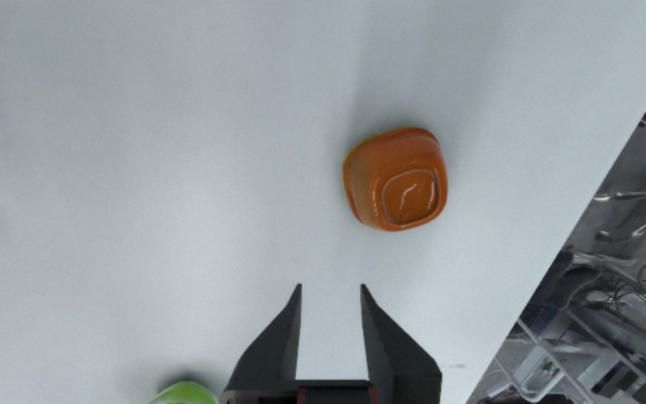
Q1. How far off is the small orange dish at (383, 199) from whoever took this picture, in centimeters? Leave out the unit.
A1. 22.0

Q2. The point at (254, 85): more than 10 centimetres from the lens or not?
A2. yep

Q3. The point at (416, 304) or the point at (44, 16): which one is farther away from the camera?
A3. point at (416, 304)

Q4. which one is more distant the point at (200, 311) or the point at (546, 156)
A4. point at (200, 311)

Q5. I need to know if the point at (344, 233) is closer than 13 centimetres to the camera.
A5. nope

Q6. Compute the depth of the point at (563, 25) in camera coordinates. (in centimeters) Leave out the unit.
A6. 22.0

